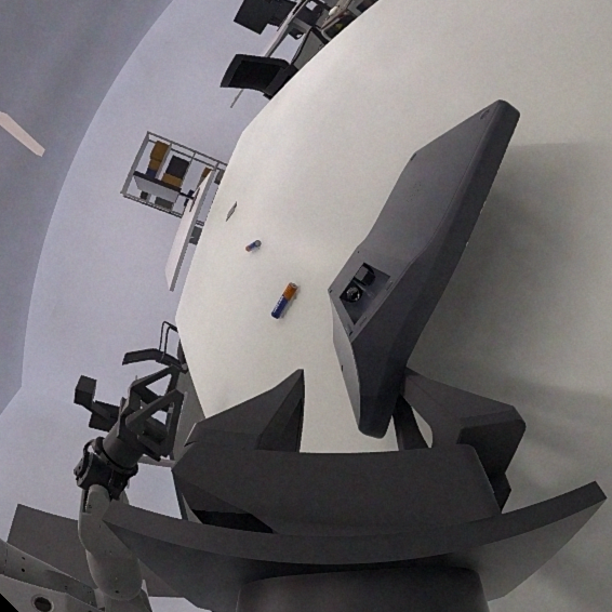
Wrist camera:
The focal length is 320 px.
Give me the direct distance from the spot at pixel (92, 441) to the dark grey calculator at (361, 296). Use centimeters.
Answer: 44.1 centimeters
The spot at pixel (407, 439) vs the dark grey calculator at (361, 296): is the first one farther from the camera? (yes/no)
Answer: no
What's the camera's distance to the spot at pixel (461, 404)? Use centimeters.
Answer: 7.7 centimeters
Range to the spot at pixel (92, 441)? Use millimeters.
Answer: 367 millimeters
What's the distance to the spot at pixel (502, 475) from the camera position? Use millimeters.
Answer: 71 millimeters
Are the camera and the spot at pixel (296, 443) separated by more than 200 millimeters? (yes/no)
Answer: no
